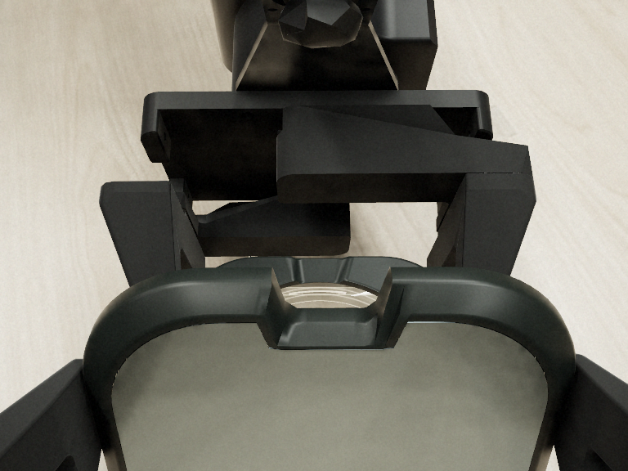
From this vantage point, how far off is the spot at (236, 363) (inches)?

4in

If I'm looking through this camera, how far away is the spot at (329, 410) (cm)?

10cm

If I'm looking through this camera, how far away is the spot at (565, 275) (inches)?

11in

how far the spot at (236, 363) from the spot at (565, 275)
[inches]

9in

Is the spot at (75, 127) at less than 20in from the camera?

Yep

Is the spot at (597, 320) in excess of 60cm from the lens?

Nope

